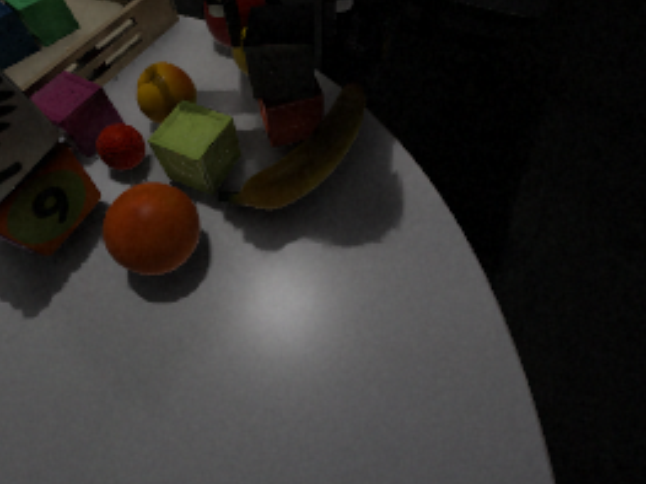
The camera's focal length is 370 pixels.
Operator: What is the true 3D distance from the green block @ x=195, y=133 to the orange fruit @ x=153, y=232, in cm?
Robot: 10 centimetres.
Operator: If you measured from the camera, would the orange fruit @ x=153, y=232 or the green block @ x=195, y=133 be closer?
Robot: The orange fruit.
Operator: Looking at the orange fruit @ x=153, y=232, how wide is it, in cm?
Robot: 7 centimetres.
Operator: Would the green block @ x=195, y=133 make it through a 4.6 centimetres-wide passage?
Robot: No.
